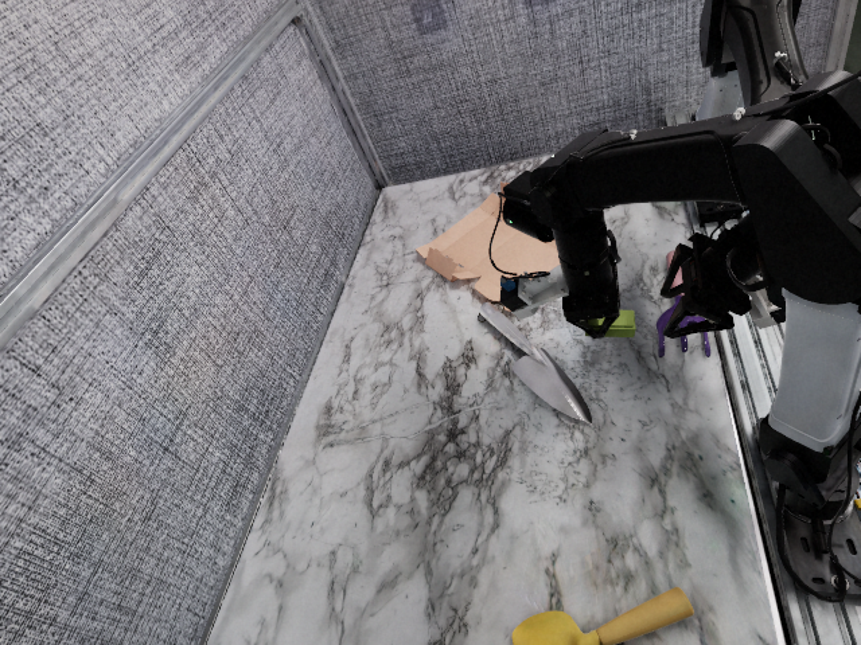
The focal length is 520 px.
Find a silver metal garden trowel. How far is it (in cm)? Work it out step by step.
Pixel: (544, 383)
Edge pixels: (520, 379), (548, 353)
Span in the image = sqrt((548 - 520)^2 + (379 - 353)^2) = 38 px
Actual span ≈ 6.2 cm
Depth = focal length * actual span / span in the image = 520 * 6.2 / 38 = 84.8 cm
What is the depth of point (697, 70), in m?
1.119
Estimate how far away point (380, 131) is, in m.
1.351
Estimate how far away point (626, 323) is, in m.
0.695
